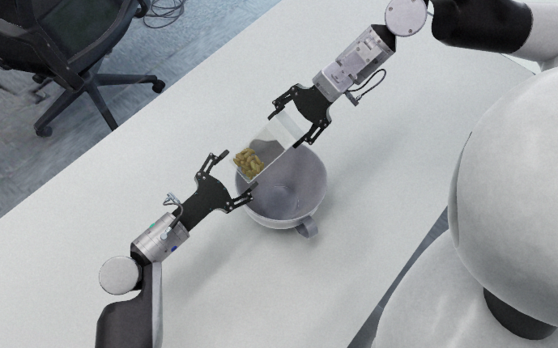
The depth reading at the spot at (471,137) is 313 millimetres.
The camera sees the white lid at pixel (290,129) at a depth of 726 millimetres.
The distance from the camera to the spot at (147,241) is 674 millimetres.
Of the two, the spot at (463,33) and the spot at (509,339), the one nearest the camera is the spot at (509,339).
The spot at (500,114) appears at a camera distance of 292 millimetres.
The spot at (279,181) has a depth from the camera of 1079 millimetres.
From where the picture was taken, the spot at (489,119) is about 301 millimetres away.
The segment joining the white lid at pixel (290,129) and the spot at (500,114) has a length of 455 millimetres.
